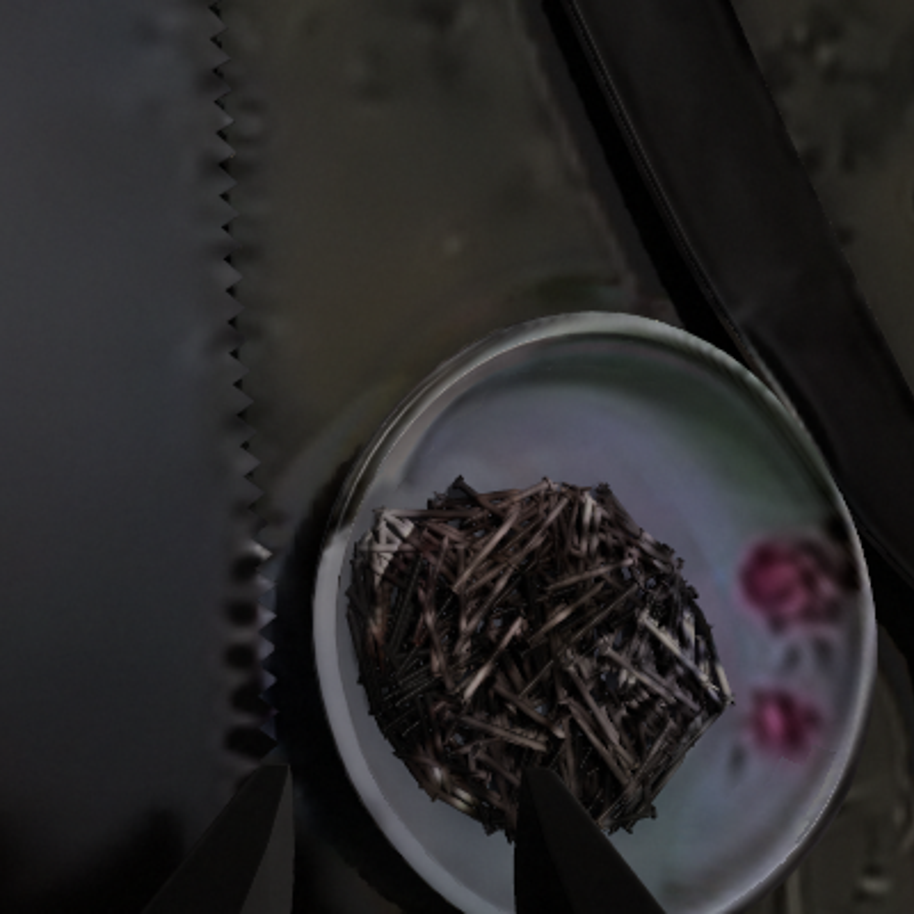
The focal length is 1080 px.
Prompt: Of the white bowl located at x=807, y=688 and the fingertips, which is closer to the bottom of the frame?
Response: the fingertips

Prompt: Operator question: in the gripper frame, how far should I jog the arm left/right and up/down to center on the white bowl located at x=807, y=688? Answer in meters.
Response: right 0.073, down 0.048

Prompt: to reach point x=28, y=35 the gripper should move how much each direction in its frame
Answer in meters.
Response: left 0.057, up 0.064, forward 0.096

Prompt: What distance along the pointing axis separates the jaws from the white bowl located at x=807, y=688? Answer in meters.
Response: 0.078

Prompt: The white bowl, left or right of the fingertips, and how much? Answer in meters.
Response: right 0.073

